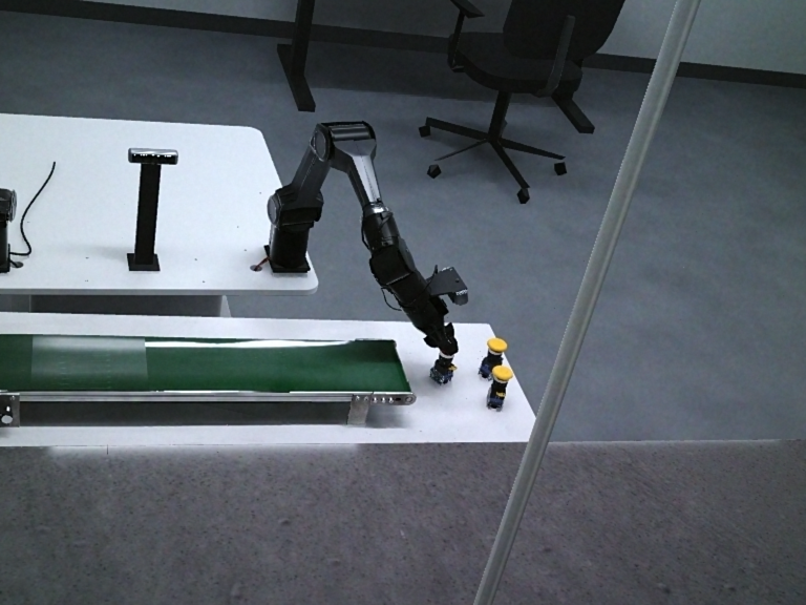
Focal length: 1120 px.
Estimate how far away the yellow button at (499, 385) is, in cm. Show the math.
Real size ≈ 7.9 cm
Edges: (495, 408), (504, 366)
Size in the image = √((504 - 495)² + (408 - 366)²) = 43 px
Depth = focal length · real size / size in the image = 1120 · 7.9 / 43 = 205.8 cm
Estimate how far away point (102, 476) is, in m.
1.56
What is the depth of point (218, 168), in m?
2.58
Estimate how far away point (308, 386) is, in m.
1.86
